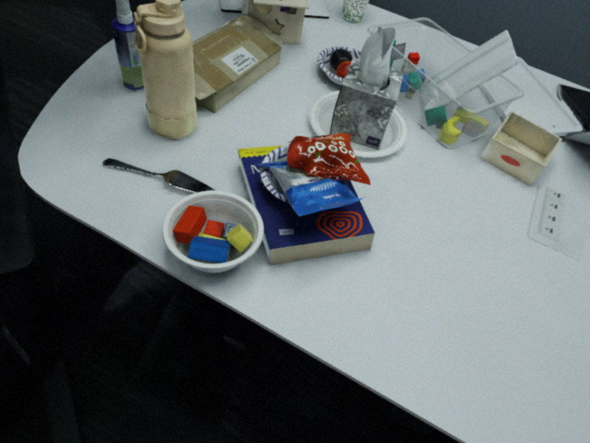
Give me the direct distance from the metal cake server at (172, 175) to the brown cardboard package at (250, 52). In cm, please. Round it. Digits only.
38
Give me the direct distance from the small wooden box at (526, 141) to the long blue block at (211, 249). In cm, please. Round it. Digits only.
81
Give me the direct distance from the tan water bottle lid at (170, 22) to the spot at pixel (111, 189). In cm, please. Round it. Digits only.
30
